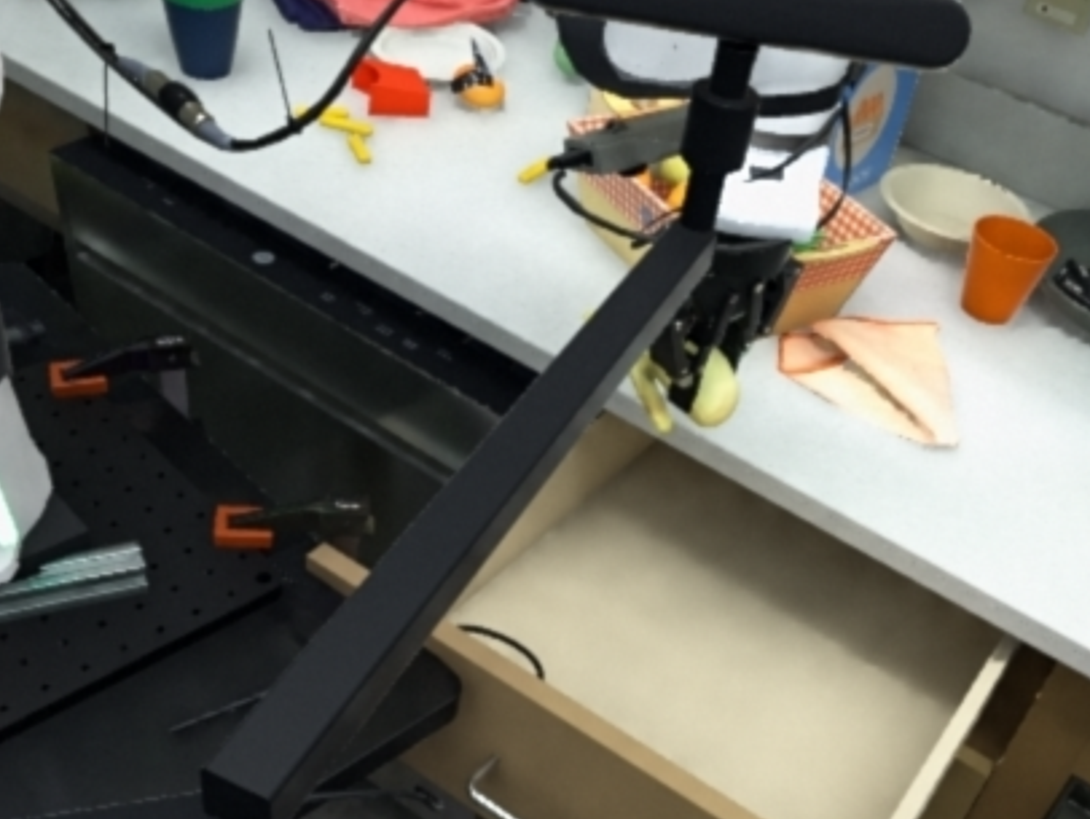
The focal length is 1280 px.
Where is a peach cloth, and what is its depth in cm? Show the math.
Location: (881, 379)
Edge pixels: (778, 372), (950, 385)
Size in the image = sqrt((950 - 778)**2 + (385 - 372)**2) = 172 px
Physical size ~ 14.9 cm
Distance from the camera = focal length * physical size / size in the image = 1280 * 14.9 / 172 = 110.9 cm
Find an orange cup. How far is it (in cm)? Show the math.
Location: (1018, 251)
Edge pixels: (974, 319), (1024, 220)
Size in the image = sqrt((1024 - 974)**2 + (319 - 220)**2) = 111 px
Physical size ~ 10.4 cm
Distance from the camera = focal length * physical size / size in the image = 1280 * 10.4 / 111 = 119.9 cm
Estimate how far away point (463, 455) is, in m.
1.156
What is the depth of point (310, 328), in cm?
118.7
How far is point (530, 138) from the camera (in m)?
1.347
